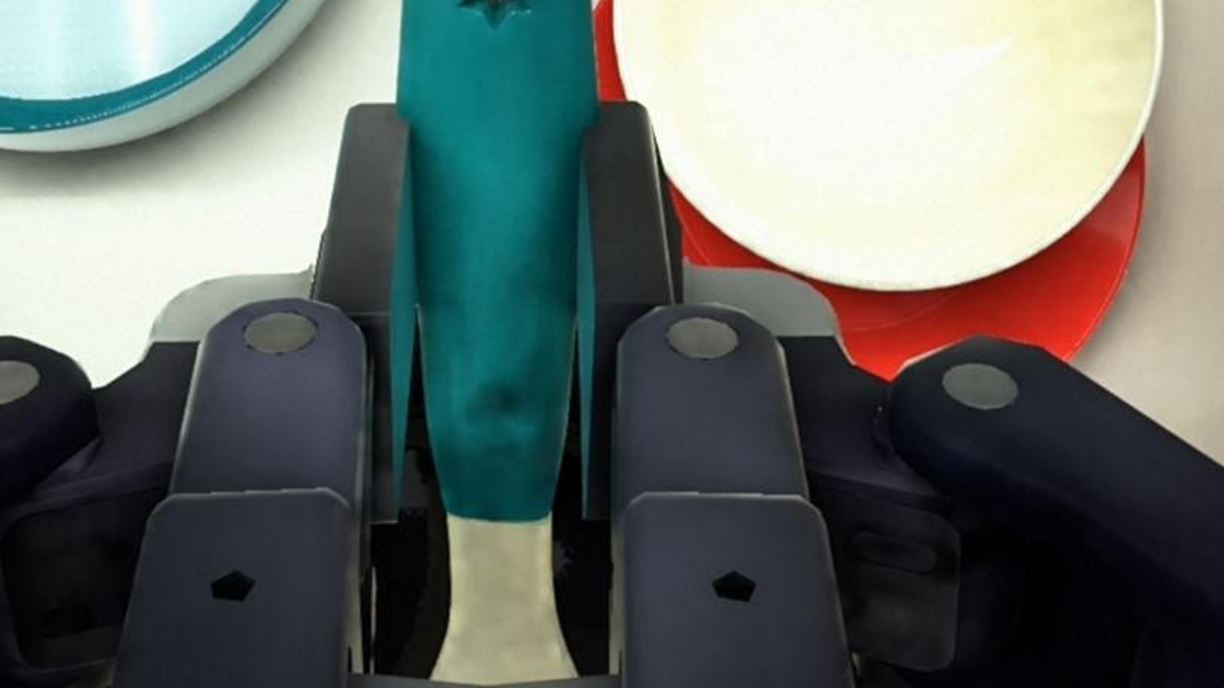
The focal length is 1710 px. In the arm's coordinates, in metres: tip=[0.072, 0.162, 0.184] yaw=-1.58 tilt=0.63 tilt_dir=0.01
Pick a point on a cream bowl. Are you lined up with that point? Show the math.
Cream bowl: at (788, 20)
Spot straight below the gripper: (515, 278)
Error right in the picture ≈ 0.047 m
Error up in the picture ≈ 0.044 m
Picture right, in the arm's axes = (cos(yaw), sin(yaw)) = (cos(-1.58), sin(-1.58)) = (-0.009, -1.000)
Picture up, in the arm's axes = (-sin(yaw), cos(yaw)) = (1.000, -0.009)
Move = error right × picture right + error up × picture up = 0.047 × (-0.009, -1.000) + 0.044 × (1.000, -0.009) = (0.044, -0.047) m
New position = tip + move = (0.072, 0.162) + (0.044, -0.047) = (0.116, 0.115) m
Distance to move = √(0.044² + (-0.047)²) = 0.064 m
Lined up (within 0.02 m)? 0.064 ≥ 0.02, so no
